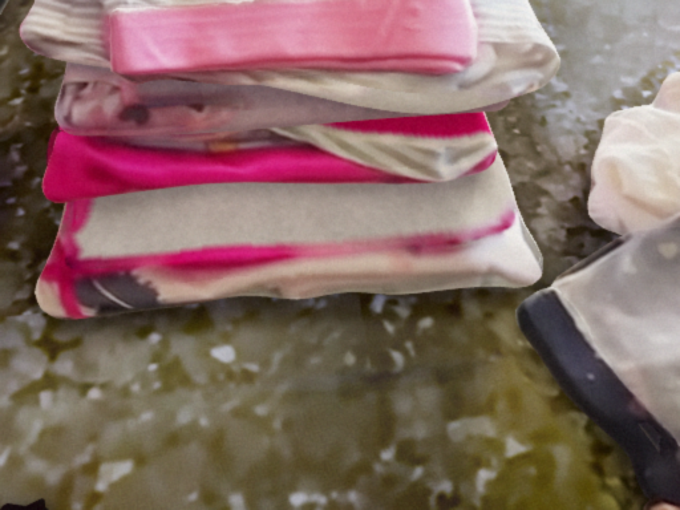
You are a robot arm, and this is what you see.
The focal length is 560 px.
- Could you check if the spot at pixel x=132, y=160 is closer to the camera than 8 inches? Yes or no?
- no
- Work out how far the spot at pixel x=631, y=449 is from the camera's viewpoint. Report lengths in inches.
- 9.6 inches or so.
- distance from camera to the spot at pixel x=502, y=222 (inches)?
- Depth: 10.5 inches.
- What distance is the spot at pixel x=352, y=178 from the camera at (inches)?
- Close to 10.3 inches.
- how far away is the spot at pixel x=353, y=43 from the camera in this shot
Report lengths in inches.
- That's 9.4 inches.
